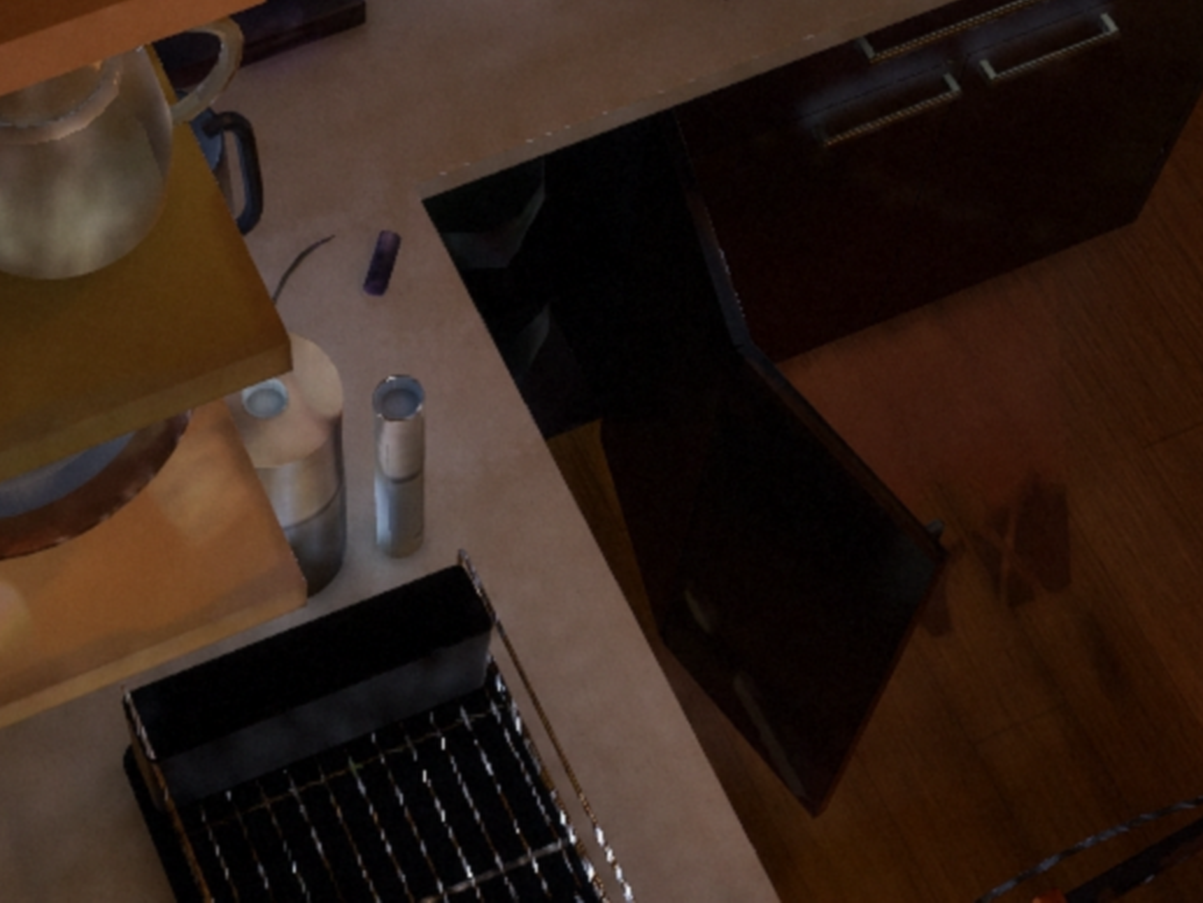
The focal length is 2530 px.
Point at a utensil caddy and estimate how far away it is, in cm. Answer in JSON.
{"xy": [408, 645], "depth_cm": 217.4}
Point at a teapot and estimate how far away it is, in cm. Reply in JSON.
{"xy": [59, 189], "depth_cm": 128.8}
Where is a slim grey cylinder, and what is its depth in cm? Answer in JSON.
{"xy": [396, 510], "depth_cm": 217.8}
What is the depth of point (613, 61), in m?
2.520
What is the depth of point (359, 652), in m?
2.155
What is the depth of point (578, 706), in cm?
220.5
